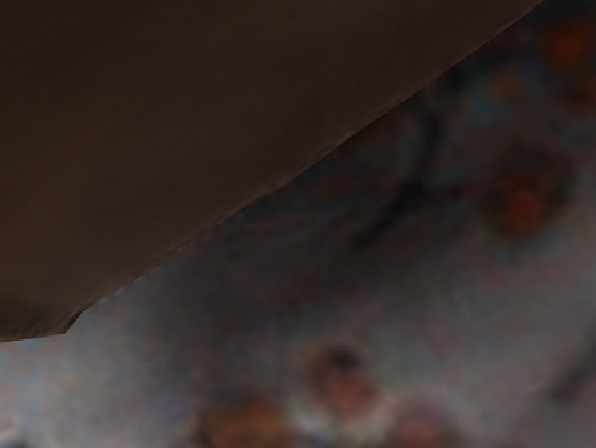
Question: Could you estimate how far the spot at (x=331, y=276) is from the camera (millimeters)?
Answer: Close to 181 millimeters.

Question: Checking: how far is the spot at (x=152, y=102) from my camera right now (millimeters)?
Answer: Roughly 107 millimeters from the viewpoint.

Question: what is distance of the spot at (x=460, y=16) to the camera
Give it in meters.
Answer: About 0.133 meters from the camera.

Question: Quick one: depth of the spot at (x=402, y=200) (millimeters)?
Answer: The depth is 177 millimeters.

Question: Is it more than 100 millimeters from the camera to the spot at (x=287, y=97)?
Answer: yep

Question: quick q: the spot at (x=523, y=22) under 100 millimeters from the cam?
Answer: nope

